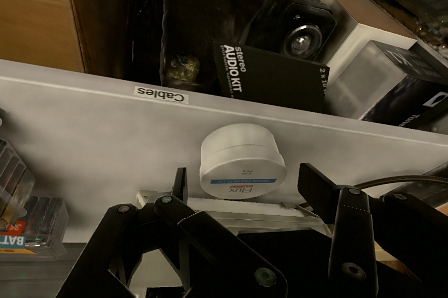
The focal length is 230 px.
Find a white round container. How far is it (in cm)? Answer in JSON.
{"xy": [243, 134], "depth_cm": 15.6}
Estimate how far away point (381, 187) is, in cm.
27.4
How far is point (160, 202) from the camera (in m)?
0.104
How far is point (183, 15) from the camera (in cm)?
33.1
